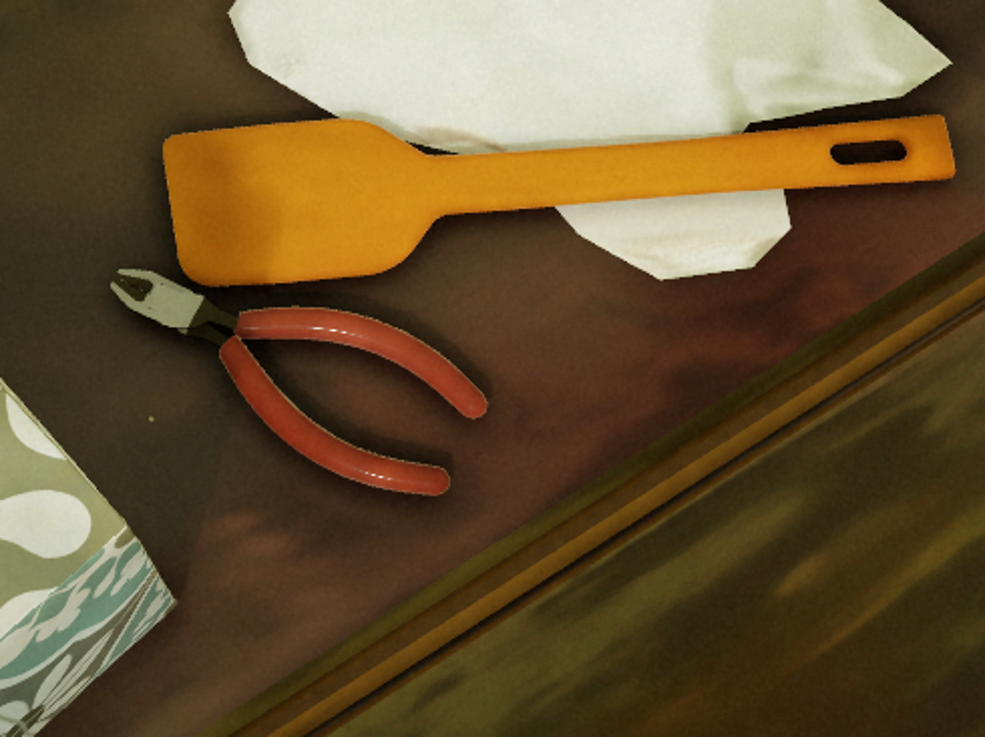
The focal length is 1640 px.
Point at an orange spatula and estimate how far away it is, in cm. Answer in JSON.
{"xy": [290, 195], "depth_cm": 53.5}
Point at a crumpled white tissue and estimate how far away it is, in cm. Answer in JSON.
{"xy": [507, 51], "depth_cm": 56.0}
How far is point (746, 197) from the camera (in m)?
0.545
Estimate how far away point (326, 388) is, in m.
0.527
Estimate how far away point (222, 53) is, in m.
0.565
